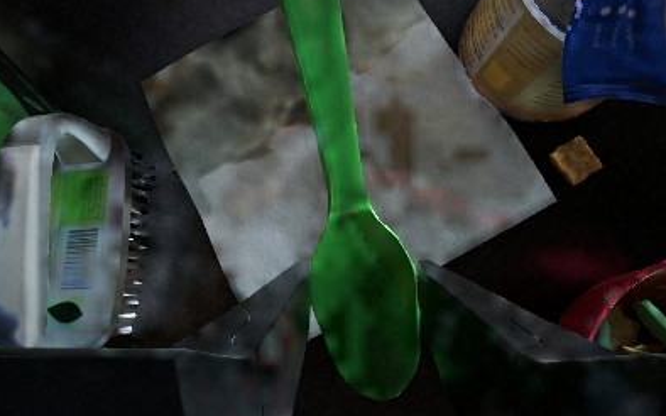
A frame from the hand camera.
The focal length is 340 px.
Input: Between the spot at pixel 533,63 and the blue packet located at 653,63, which is further from where the shot was taken?
Output: the spot at pixel 533,63
Input: Not the pixel distance, the real one: how far is the green spoon located at 381,284 from the spot at pixel 533,63?
Output: 4.6 inches
Input: What's the depth to the cereal square located at 573,151?
Output: 7.2 inches
Input: How far are the spot at pixel 310,131 and the cereal square located at 573,151 from each other?
Output: 5.5 inches
Input: The green spoon located at 381,284 — depth?
Output: 4.4 inches
Input: Identify the one closer to the camera: the spot at pixel 174,41 or the spot at pixel 438,347.
Output: the spot at pixel 438,347
Input: Work out how far the spot at pixel 310,131 is from the camera's viewpoint.
Output: 7.3 inches
